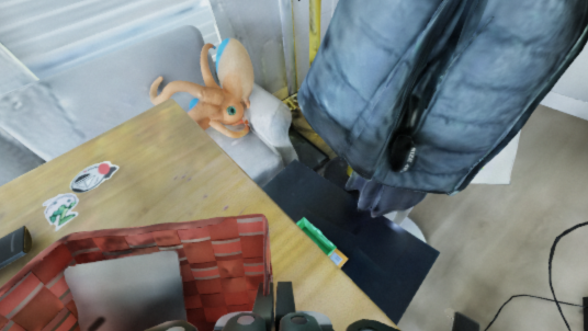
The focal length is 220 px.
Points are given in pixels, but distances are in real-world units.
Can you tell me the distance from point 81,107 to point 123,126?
820 millimetres

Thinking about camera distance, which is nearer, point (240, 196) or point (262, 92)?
point (240, 196)

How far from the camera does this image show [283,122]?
3.349 ft

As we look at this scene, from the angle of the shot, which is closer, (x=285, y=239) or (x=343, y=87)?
(x=285, y=239)

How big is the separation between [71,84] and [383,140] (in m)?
1.159

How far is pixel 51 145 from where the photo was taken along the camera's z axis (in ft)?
2.815

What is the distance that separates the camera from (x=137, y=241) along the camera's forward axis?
4.98 inches

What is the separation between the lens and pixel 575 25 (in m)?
0.310

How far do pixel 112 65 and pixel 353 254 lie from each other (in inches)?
46.94

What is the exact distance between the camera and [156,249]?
13.0 cm

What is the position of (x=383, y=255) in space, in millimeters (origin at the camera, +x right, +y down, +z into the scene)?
(276, 290, 704)

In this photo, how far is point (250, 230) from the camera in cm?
13.3

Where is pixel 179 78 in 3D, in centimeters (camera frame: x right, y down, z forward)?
(-56.1, -41.4, 105.4)

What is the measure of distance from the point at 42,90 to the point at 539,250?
2200 mm

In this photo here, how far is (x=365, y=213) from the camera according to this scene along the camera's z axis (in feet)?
2.620

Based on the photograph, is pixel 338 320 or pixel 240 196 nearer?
pixel 338 320

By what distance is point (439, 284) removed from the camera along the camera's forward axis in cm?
99.8
